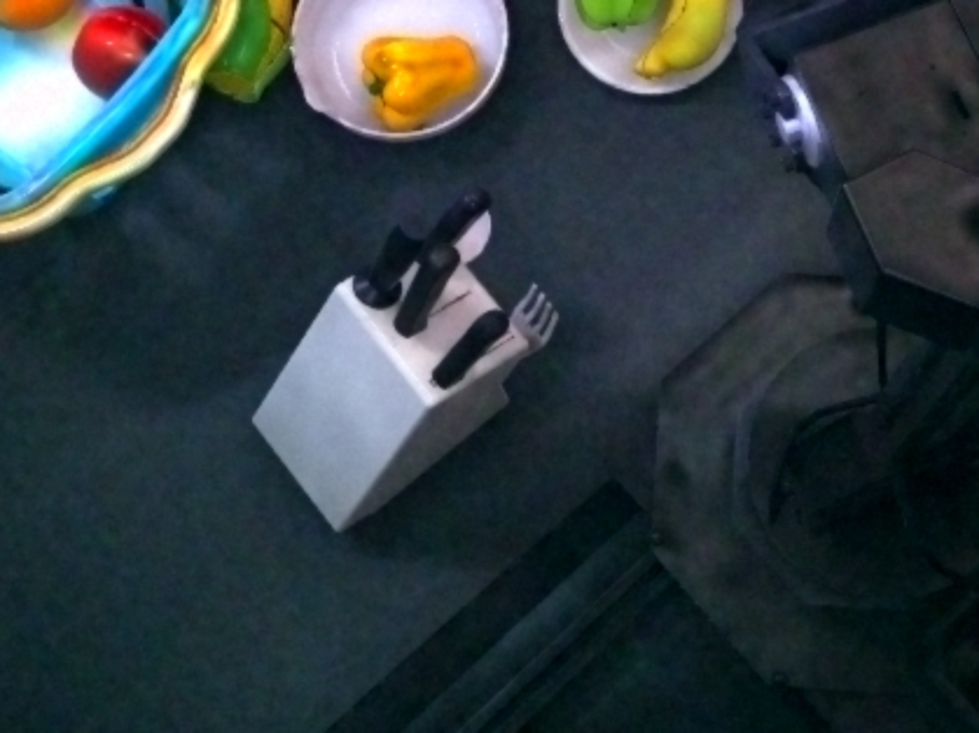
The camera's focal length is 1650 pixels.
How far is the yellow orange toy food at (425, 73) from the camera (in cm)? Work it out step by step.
Physical size ≈ 5.6 cm
Endpoints: (380, 96), (471, 50)
Size in pixels = √((471 − 380)² + (96 − 50)²) = 102 px
Distance from the camera = focal length × physical size / size in pixels = 1650 × 5.6 / 102 = 90.6 cm
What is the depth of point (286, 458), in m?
0.826
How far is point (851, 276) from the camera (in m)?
0.438
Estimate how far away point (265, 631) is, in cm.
83.1
